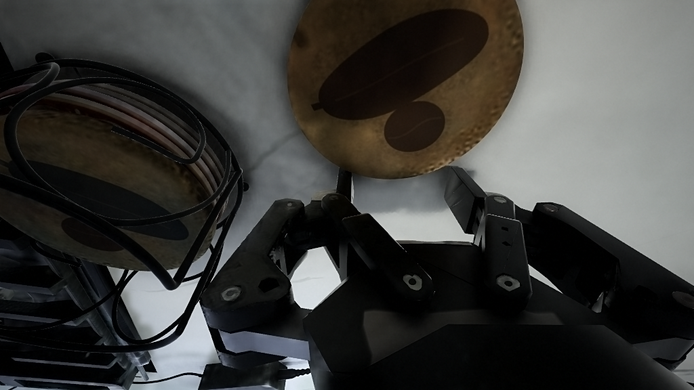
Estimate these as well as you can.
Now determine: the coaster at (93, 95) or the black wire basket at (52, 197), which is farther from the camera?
the coaster
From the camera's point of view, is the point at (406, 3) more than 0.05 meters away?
yes
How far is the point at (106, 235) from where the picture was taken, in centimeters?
7.8 centimeters
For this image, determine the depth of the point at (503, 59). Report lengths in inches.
4.5 inches
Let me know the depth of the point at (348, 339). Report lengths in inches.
2.7 inches
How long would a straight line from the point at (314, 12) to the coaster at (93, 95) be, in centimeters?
9.2 centimeters
